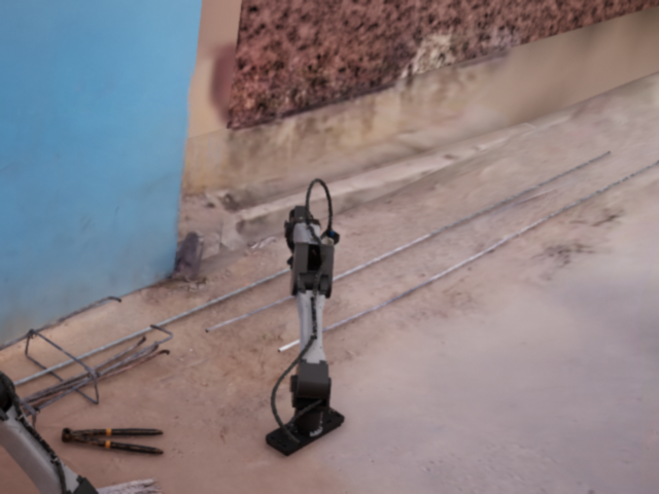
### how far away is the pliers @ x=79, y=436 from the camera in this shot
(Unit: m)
About 2.65 m.

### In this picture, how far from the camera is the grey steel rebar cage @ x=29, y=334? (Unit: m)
About 2.86 m.

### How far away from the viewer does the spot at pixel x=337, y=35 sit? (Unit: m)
About 3.48 m.

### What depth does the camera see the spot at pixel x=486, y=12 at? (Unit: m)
About 4.04 m.

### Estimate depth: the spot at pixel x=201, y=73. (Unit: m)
About 3.13 m.

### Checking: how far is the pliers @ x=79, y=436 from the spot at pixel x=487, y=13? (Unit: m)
About 2.09 m.

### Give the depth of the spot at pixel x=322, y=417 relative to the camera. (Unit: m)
About 2.82 m.

